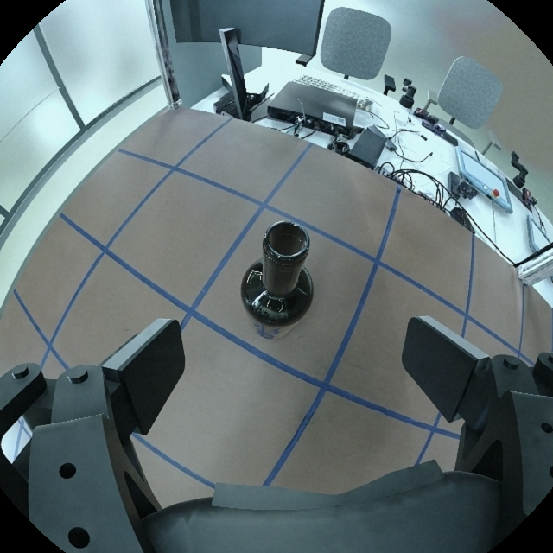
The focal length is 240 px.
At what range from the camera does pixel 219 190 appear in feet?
1.503

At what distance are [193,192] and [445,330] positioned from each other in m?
0.491

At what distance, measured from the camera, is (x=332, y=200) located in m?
0.464

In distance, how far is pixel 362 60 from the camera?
1.144 m

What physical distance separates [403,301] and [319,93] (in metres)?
0.779

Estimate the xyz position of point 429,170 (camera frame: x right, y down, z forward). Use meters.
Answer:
(0.533, -0.368, 0.658)

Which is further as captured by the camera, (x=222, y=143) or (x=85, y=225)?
(x=222, y=143)

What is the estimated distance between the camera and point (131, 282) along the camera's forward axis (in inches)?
14.92

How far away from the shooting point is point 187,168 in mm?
480

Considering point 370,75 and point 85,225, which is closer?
point 85,225

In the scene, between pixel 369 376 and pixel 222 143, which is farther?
pixel 222 143

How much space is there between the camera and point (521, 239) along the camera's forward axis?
1.978ft

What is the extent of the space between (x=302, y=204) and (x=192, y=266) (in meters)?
0.241

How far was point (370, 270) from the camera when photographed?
413 millimetres

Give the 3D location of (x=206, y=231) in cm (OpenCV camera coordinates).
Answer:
(-12.9, -8.3, 42.2)

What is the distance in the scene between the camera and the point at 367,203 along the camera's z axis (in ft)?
1.539

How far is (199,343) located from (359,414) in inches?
11.02
